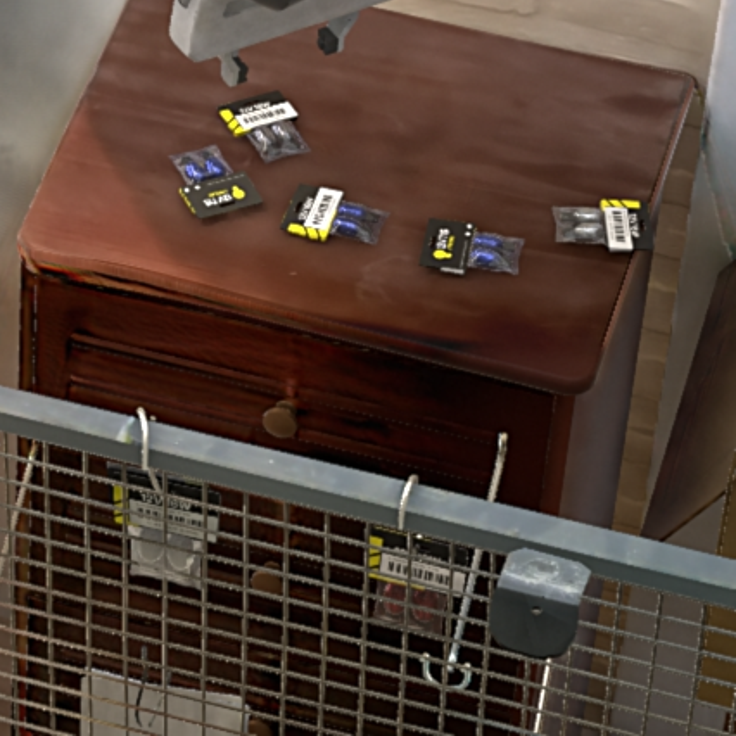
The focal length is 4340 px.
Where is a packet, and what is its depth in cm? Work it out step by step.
Location: (273, 139)
Endpoints: (235, 136), (297, 119)
Size in pixels = √((297 − 235)² + (136 − 119)²) = 64 px
Actual size ≈ 5.6 cm
Depth = focal length × actual size / size in pixels = 4340 × 5.6 / 64 = 379.8 cm
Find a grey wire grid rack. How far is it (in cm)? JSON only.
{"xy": [541, 550], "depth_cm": 241.2}
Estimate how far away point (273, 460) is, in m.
2.447
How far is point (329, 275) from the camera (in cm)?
349.4
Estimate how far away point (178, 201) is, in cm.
355.5
